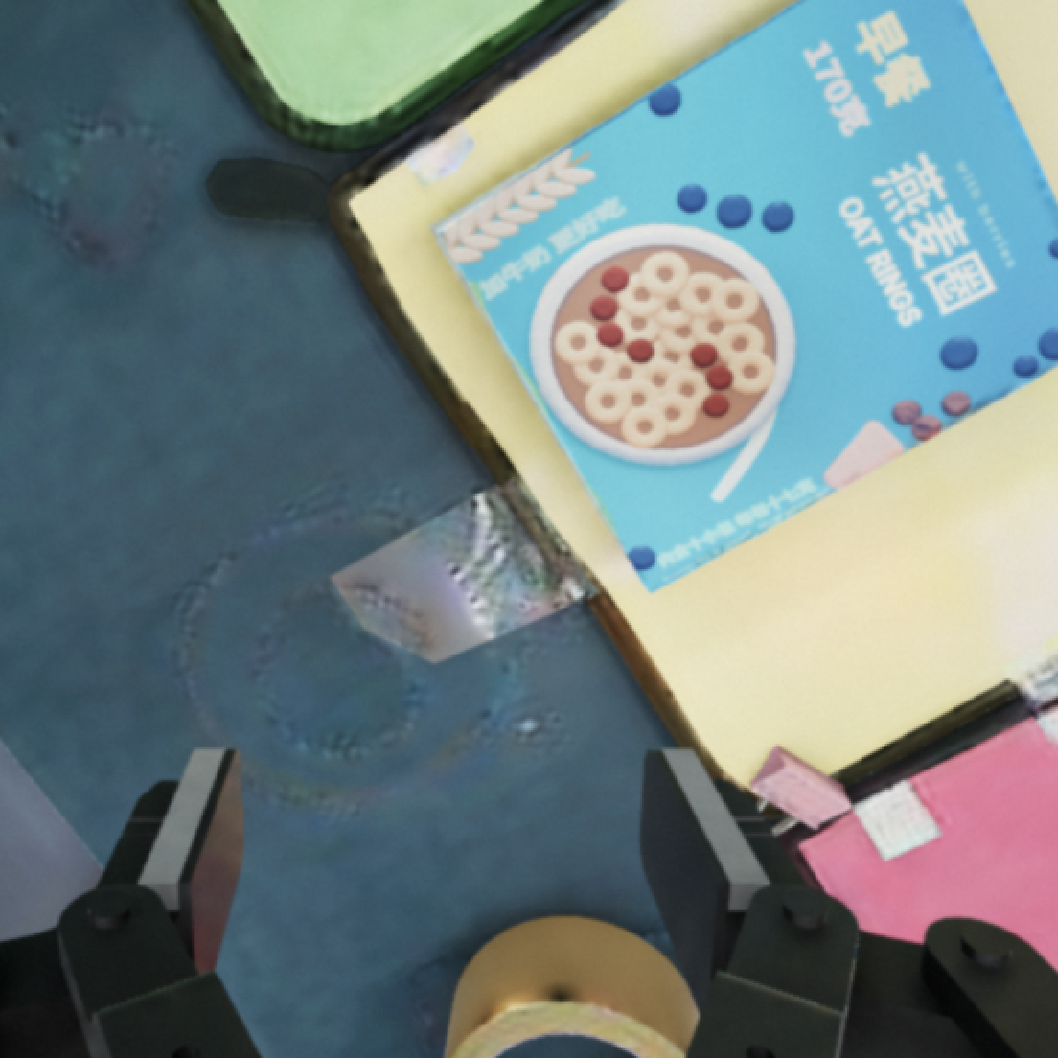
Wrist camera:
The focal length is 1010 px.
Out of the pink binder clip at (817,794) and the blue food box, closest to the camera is the blue food box.
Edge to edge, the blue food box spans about 16.5 centimetres.
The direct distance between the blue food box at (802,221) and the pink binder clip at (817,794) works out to 21.3 centimetres.
